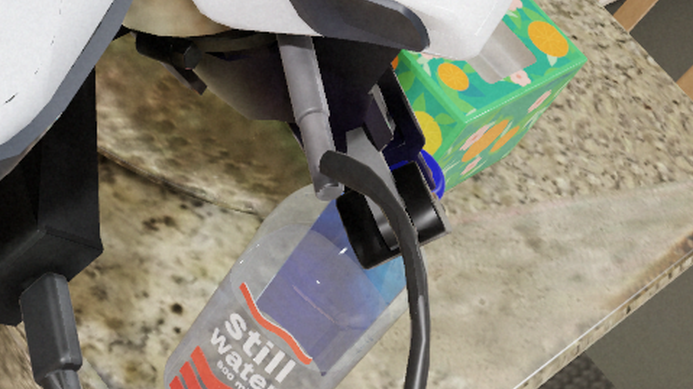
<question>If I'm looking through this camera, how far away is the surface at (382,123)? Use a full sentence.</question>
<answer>Along the camera's viewing axis, the surface at (382,123) is 14.0 inches out.</answer>
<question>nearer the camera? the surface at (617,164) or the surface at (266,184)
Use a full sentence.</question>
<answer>Depth-wise, of the surface at (617,164) and the surface at (266,184), the nearer is the surface at (266,184).</answer>
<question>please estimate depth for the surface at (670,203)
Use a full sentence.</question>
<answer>Looking through the camera, the surface at (670,203) is about 32.8 inches away.</answer>
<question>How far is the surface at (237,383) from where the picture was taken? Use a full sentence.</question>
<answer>From where the picture was taken, the surface at (237,383) is about 20.3 inches away.</answer>
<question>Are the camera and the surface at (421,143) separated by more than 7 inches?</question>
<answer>yes</answer>
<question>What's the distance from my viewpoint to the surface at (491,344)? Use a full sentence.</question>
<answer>By my estimate, the surface at (491,344) is 26.8 inches from the camera.</answer>
